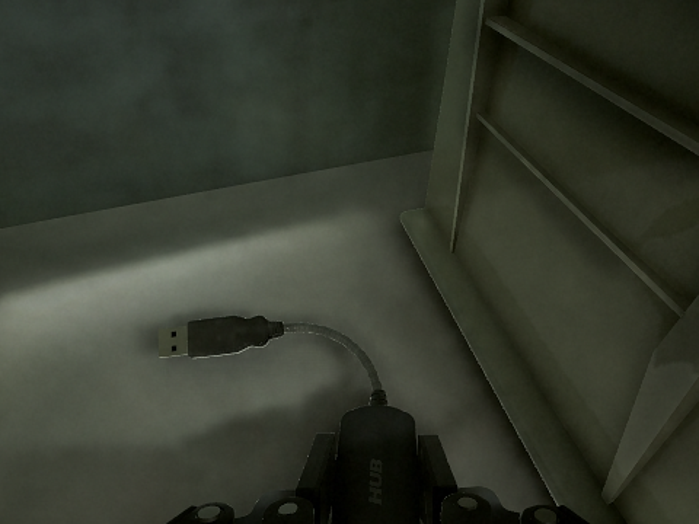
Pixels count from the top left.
Give me the depth of the black usb hub at (x=363, y=456).
Options: 14.5 centimetres | 32.0 centimetres | 21.5 centimetres
14.5 centimetres
How far off is the black usb hub at (x=363, y=456) from the surface at (x=644, y=185)?
Options: 12.4 centimetres | 8.2 centimetres
12.4 centimetres
Find which of the surface at (x=411, y=195) and the surface at (x=669, y=310) lies farther from the camera.
Options: the surface at (x=411, y=195) | the surface at (x=669, y=310)
the surface at (x=411, y=195)
